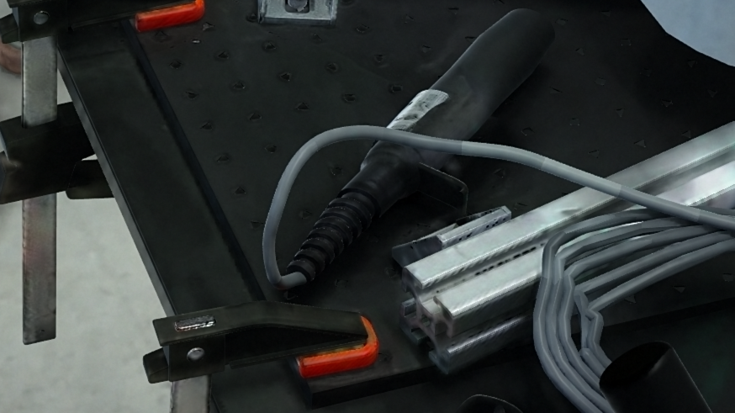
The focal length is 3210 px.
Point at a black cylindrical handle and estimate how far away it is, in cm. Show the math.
Pixel: (489, 74)
Endpoints: (455, 61), (499, 105)
Size in the image = sqrt((499 - 455)**2 + (105 - 61)**2) = 62 px
True size ~ 3.1 cm
Depth = focal length * true size / size in the image = 3210 * 3.1 / 62 = 160.5 cm
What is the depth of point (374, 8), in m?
1.680
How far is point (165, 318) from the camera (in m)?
1.446
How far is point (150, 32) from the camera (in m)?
1.658
